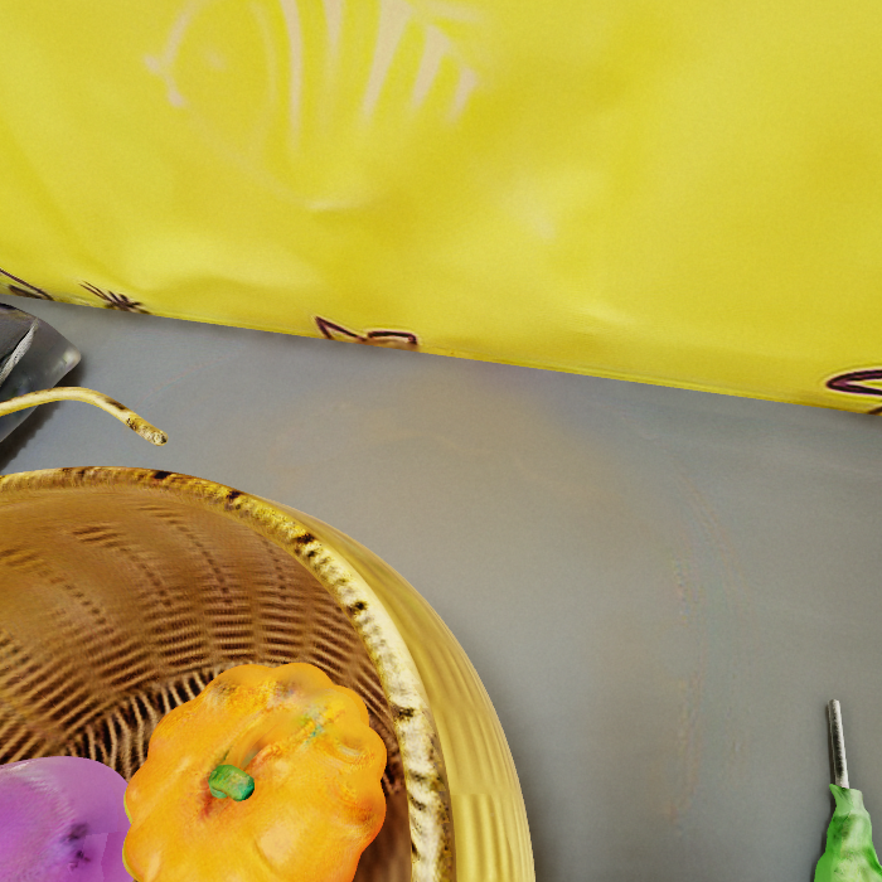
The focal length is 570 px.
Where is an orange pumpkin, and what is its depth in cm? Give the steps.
Position in the image: (289, 834)
Edge pixels: (148, 752), (361, 853)
Span in the image = √((361 − 148)² + (853 − 752)²) = 236 px
Actual span ≈ 7.6 cm
Distance = focal length × actual span / span in the image = 570 × 7.6 / 236 = 18.4 cm
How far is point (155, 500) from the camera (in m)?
0.190
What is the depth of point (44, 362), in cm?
36.4
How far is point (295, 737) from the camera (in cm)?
18.3
